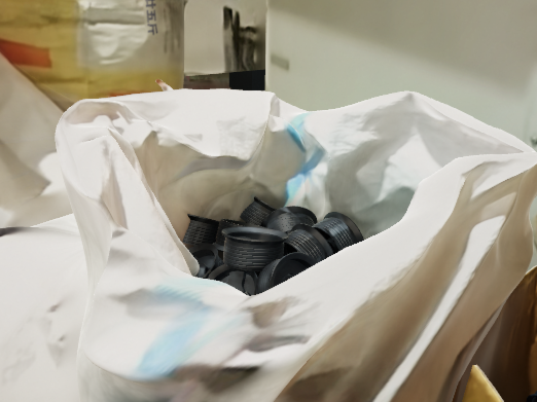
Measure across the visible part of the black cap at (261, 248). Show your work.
True size ≈ 6.6 cm
Edges: (224, 247), (283, 250)
Size in pixels = sqrt((283 - 224)^2 + (250 - 247)^2) = 59 px
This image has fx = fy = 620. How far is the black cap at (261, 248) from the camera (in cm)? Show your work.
Depth = focal length * true size / size in pixels = 620 * 6.6 / 59 = 69.4 cm
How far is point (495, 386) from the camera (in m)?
0.807
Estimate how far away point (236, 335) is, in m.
0.496
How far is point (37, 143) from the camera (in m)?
1.288
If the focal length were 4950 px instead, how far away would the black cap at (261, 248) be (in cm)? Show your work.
Depth = focal length * true size / size in pixels = 4950 * 6.6 / 59 = 553.7 cm
